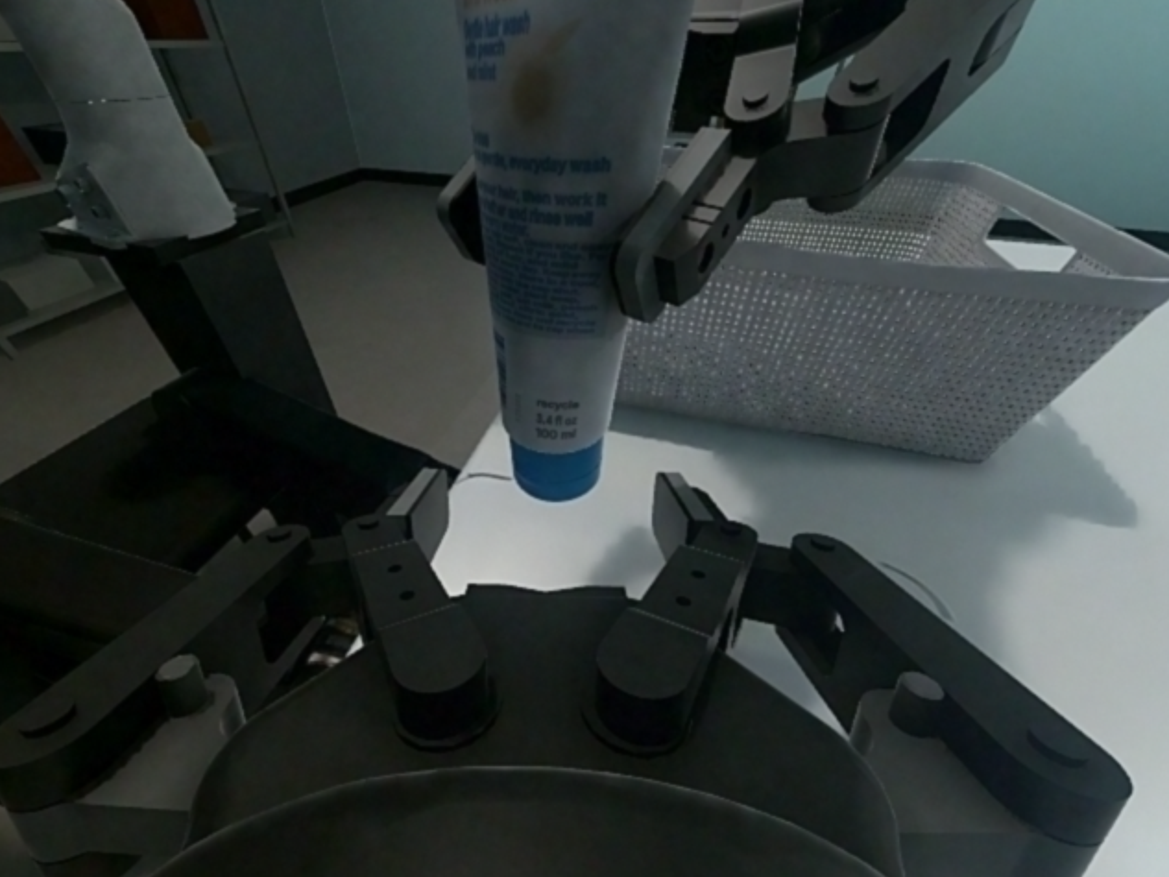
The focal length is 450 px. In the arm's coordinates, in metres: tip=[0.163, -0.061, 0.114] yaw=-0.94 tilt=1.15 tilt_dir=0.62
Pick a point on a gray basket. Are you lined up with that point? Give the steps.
Gray basket: pixel (924, 336)
Going straight down, the gripper lands at: (548, 623)
Gap right in the image ~ 0.206 m
Gap up in the image ~ 0.128 m
Image right, in the arm's axes = (cos(yaw), sin(yaw)) = (cos(-0.94), sin(-0.94)) = (0.590, -0.808)
Image up, in the arm's axes = (-sin(yaw), cos(yaw)) = (0.808, 0.590)
Move = gap right * image right + gap up * image up = 0.206 * (0.590, -0.808) + 0.128 * (0.808, 0.590) = (0.225, -0.091) m
Goal = tip + move = (0.163, -0.061) + (0.225, -0.091) = (0.388, -0.152) m
Distance to move = sqrt(0.225**2 + (-0.091)**2) = 0.243 m
Lined up (within 0.02 m)? 0.243 >= 0.02, so no
